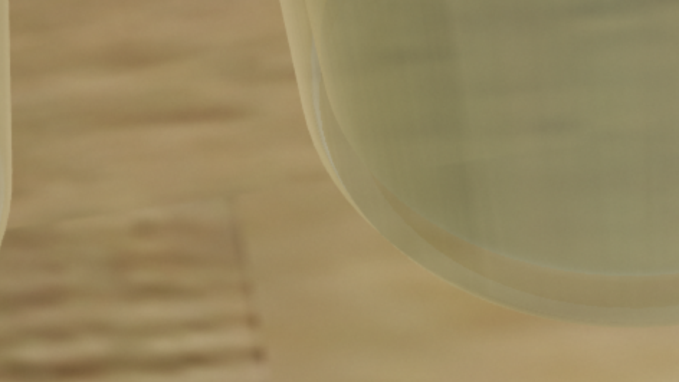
* **the spot at (62, 134) camera range:** 0.563 meters
* **the spot at (158, 115) depth:** 0.564 meters
* **the spot at (16, 162) z distance from camera:** 0.561 meters
* **straight-line distance the spot at (158, 115) to the spot at (246, 305):** 0.029 meters
* **depth of the spot at (508, 346):** 0.540 meters
* **the spot at (246, 305) depth from viewpoint:** 0.546 meters
